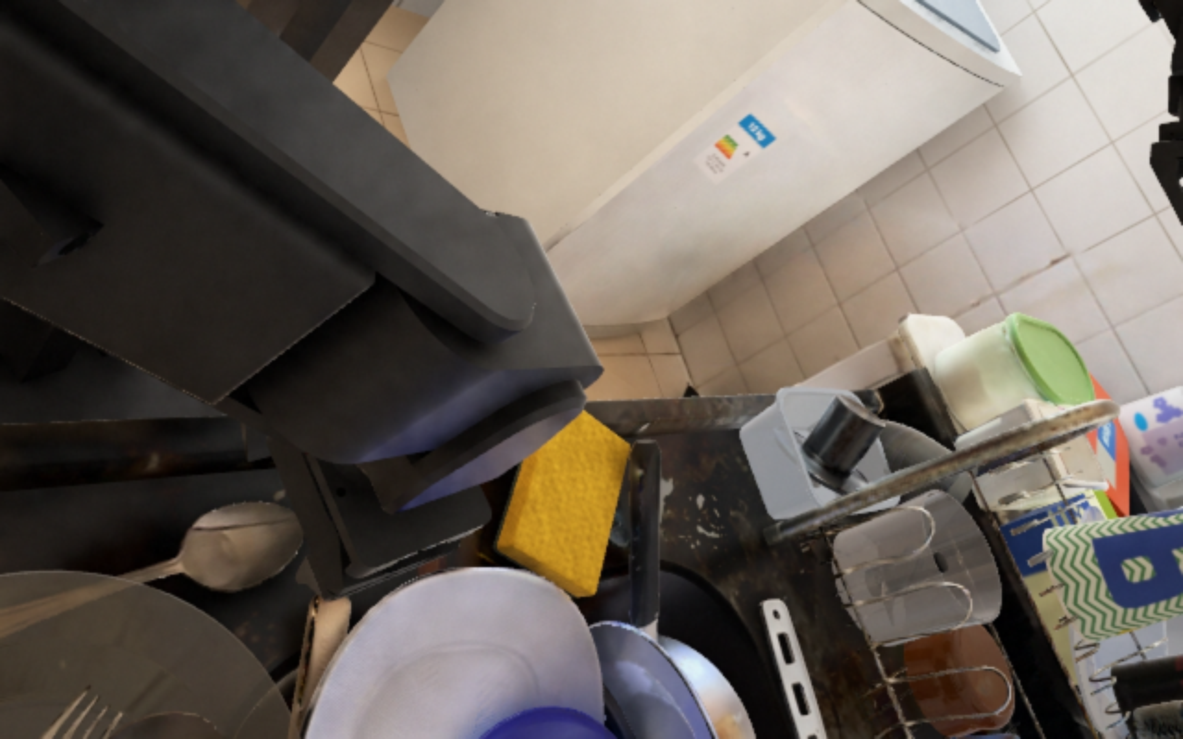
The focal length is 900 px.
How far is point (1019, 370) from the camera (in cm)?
92.7
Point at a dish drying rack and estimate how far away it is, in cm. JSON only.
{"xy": [984, 453], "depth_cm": 67.8}
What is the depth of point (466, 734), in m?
0.534
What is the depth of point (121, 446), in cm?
42.6
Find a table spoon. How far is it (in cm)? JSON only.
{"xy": [217, 562], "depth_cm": 44.7}
